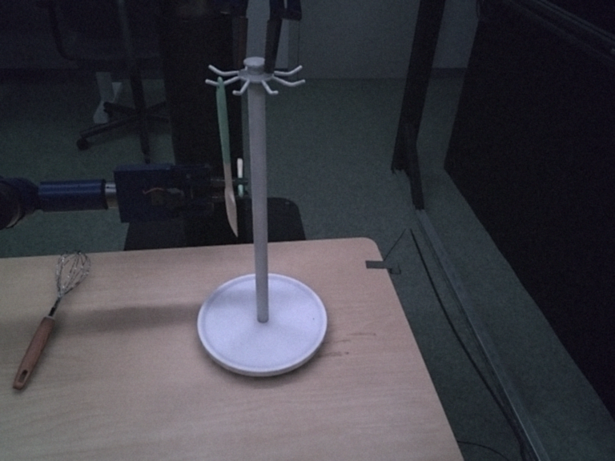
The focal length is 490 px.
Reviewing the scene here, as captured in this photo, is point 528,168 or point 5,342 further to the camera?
point 528,168

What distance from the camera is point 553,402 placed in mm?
1405

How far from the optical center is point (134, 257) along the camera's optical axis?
3.055 feet

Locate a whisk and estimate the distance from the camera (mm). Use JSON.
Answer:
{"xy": [29, 358], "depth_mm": 718}

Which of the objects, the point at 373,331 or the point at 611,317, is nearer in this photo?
the point at 373,331

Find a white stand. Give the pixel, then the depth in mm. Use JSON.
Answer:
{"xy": [247, 328], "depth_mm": 777}

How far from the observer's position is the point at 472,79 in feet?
6.906

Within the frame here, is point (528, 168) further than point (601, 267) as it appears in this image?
Yes

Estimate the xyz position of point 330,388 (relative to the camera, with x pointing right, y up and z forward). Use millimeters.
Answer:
(34, -235, 724)

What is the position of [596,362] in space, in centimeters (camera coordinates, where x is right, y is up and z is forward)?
(85.0, -38.9, 142.9)

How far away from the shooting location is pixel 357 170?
93.68 inches

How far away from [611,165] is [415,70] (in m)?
0.925

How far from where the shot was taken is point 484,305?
170.0 centimetres

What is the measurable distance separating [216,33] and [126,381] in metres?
0.626

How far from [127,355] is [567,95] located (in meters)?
1.448

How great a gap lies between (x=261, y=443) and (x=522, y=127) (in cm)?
153.1

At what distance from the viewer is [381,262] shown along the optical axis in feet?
3.108

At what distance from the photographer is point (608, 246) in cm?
135.9

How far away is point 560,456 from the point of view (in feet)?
4.195
